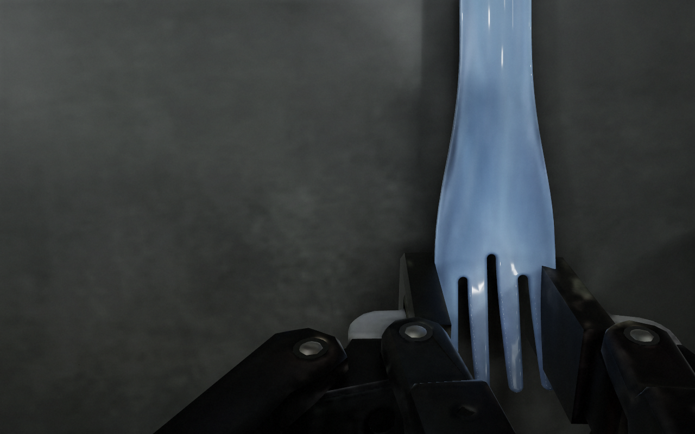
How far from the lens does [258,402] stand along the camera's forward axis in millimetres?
100

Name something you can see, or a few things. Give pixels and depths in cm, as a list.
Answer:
- light blue plastic fork [492,150]: 15.2 cm

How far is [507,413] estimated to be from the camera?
18.9 cm

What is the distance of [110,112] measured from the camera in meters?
0.157

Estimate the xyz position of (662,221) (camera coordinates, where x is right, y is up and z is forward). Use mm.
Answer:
(82, -1, 179)

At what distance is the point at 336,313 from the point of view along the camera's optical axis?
6.92 inches

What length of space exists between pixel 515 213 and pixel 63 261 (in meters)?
0.107

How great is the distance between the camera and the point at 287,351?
0.114 metres

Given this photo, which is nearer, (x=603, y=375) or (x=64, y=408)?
(x=603, y=375)

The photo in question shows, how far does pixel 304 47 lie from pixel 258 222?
43 millimetres

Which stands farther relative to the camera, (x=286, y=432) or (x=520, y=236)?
(x=520, y=236)

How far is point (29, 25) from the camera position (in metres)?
0.150

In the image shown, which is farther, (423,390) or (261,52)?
(261,52)

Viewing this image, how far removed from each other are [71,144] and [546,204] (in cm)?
10.8

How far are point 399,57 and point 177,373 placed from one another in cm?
9.6

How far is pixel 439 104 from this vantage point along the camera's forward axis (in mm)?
164

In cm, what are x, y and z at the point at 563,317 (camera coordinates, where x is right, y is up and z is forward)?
(4.4, -2.0, 14.0)

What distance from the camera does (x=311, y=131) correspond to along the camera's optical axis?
0.163 meters
